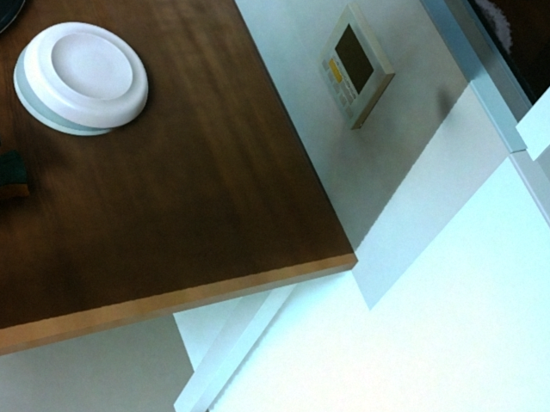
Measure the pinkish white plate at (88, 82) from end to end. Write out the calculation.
Real span ≈ 18.2 cm
Opposite edges: (28, 45), (145, 104)
Span in the image = sqrt((145 - 28)^2 + (104 - 45)^2) = 131 px
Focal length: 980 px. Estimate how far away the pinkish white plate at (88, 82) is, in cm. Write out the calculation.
Depth = focal length * real span / span in the image = 980 * 18.2 / 131 = 136.2 cm
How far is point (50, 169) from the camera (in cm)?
133.2
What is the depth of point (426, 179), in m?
1.218
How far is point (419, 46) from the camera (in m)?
1.188
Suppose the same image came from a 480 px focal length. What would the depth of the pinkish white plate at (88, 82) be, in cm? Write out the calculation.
Depth = focal length * real span / span in the image = 480 * 18.2 / 131 = 66.7 cm
